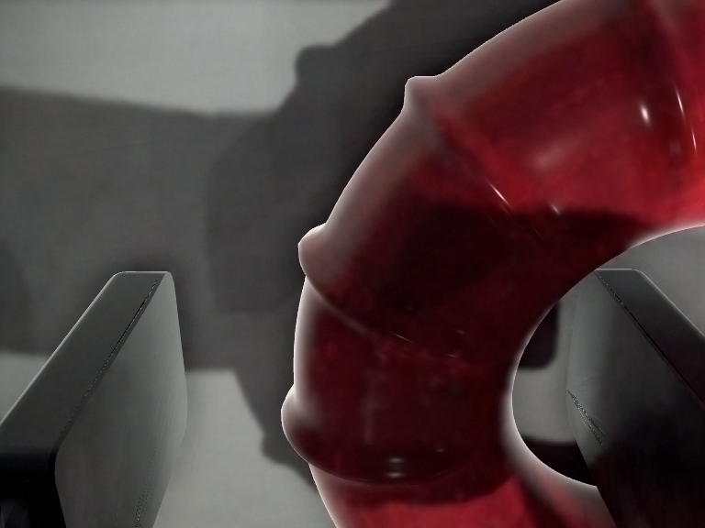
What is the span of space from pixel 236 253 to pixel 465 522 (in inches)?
1.75

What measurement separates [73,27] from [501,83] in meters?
0.05

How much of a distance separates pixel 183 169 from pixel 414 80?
0.04m

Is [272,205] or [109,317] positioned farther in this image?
[272,205]

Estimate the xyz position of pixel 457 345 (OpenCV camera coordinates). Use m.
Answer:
(0.010, 0.008, 0.069)

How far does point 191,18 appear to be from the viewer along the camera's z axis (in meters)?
0.09

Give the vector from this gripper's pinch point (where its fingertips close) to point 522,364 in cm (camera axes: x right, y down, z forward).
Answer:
(2.1, 0.5, 0.9)

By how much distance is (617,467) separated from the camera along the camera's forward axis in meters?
0.07

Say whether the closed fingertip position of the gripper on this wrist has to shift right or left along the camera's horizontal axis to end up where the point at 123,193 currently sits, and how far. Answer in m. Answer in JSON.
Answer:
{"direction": "left", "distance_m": 0.033}

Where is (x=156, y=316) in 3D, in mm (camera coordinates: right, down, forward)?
(-21, 6, 78)

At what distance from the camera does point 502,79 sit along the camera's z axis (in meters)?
0.07

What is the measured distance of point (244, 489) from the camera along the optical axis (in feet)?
0.36

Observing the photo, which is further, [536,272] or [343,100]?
[343,100]

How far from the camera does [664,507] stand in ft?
0.20

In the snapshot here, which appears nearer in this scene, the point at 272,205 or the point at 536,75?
the point at 536,75

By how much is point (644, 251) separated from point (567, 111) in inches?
1.55

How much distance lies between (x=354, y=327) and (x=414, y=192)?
1.5 centimetres

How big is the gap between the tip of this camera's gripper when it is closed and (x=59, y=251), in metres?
0.04

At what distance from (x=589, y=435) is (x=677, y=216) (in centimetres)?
2.9

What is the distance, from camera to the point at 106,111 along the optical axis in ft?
0.29

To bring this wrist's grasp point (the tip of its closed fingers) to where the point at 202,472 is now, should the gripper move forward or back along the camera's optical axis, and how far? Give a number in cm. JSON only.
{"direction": "forward", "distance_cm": 1.8}

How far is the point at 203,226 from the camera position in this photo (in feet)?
0.31

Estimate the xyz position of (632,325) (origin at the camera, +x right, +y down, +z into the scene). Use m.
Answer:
(0.027, 0.006, 0.070)

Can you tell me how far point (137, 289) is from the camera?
7.8 centimetres

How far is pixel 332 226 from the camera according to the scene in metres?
0.08
